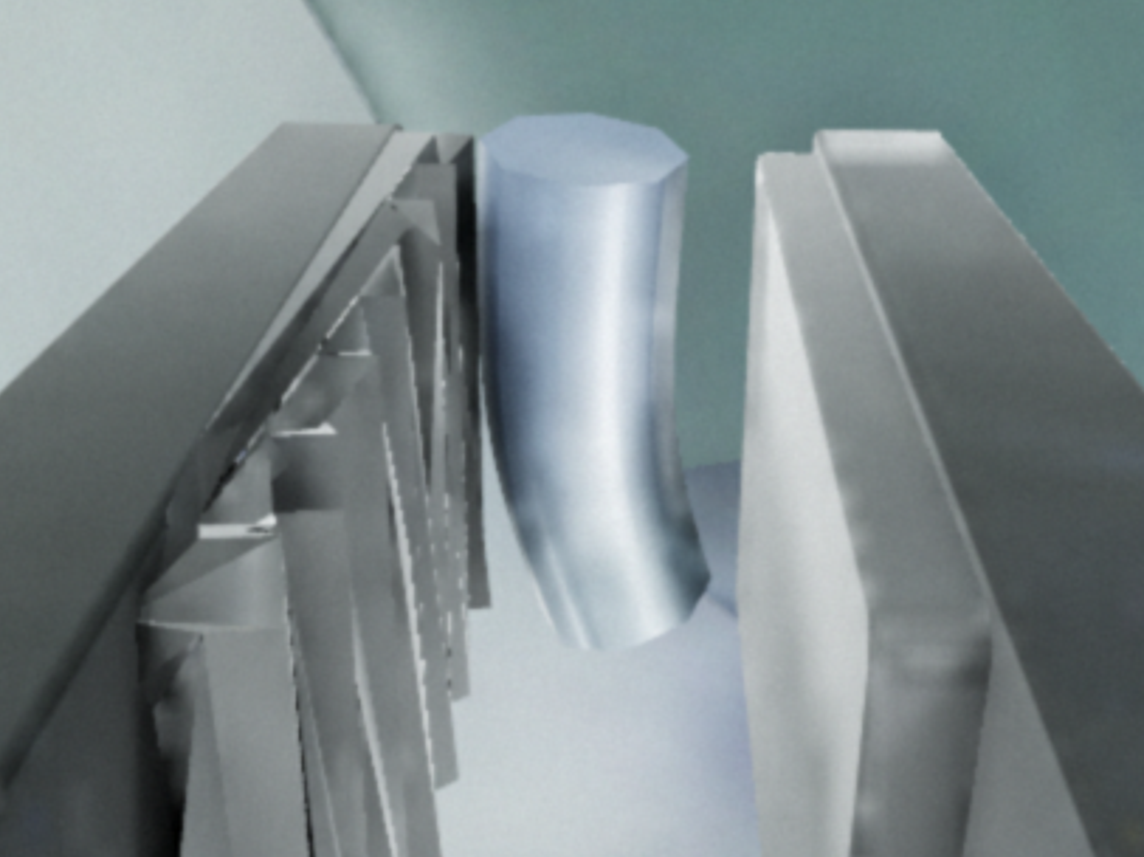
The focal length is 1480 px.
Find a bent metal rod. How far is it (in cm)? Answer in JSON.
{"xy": [612, 458], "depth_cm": 7.5}
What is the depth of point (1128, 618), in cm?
3.5
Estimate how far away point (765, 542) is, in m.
0.068
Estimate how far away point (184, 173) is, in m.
0.127
